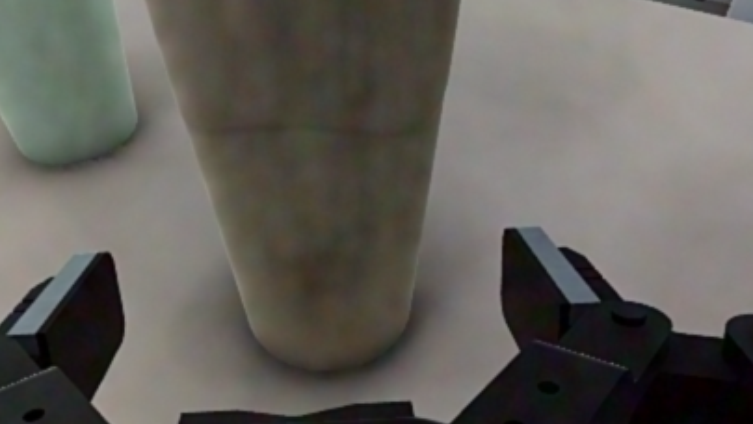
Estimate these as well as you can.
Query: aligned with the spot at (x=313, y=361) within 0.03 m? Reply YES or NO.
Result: NO
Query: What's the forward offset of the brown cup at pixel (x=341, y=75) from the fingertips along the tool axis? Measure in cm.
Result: 1.5
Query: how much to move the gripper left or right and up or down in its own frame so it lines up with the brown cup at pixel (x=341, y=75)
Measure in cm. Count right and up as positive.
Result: (0.7, 4.2)
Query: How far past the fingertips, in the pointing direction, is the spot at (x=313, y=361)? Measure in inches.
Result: 2.7
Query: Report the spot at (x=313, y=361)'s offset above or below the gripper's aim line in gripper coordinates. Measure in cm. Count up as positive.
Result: -6.9
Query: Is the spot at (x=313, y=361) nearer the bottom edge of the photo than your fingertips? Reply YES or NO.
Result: YES
